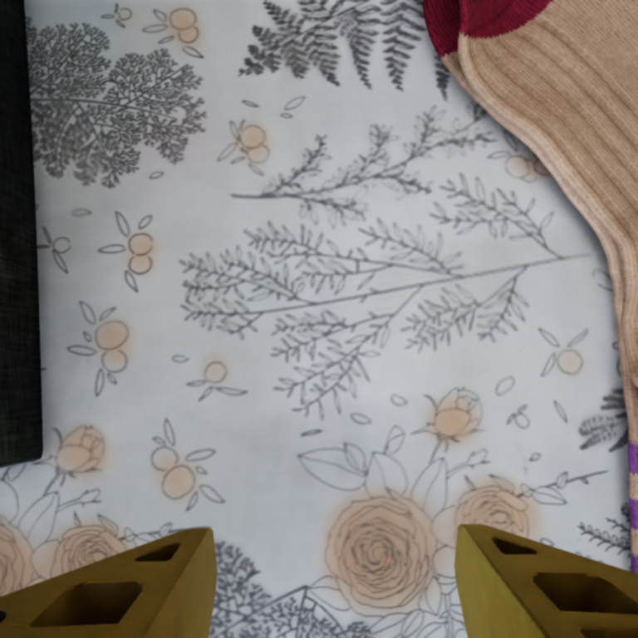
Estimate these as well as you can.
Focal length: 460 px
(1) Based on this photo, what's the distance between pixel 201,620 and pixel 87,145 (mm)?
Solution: 178 millimetres.
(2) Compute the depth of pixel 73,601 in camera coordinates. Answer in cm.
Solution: 6.7 centimetres.
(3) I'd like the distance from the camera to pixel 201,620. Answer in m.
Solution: 0.081 metres.
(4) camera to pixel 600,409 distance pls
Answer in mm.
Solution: 169 millimetres.
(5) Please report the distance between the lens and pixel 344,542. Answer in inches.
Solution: 6.6 inches.
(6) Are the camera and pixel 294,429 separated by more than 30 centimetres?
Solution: No.
